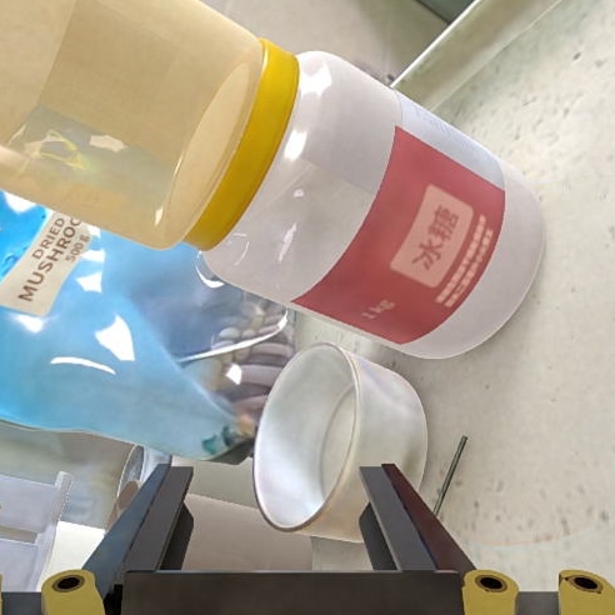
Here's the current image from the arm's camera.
Tell me if pixel (604, 614) is farther away than the big jar @ (398, 265).
Answer: No
ok so pixel (10, 204) and pixel (345, 373), which one is further away from the camera in this shot
Reply in plain English.
Answer: That's pixel (10, 204).
From the camera, how far is pixel (4, 421) in cm? Reply in plain English.
Answer: 41.0 centimetres from the camera.
What's the range from the camera to pixel (455, 155) in cm? Reply in plain English.
Answer: Roughly 29.2 centimetres from the viewpoint.
Please determine how far apart pixel (4, 421) and pixel (604, 614) are. (in cm) Reply in plain English.
Answer: They're about 41.2 centimetres apart.
How far away from the viewer does pixel (466, 283) sit in cm? Reply in plain English.
Answer: 30.1 centimetres from the camera.
Looking at this photo, what's the depth of pixel (229, 208) in cm? Reply in plain English.
Answer: Roughly 26.0 centimetres.
Checking: how far is pixel (455, 155) from the big jar @ (398, 265) in cm? Reply in plain English.
Answer: I get 6.7 centimetres.
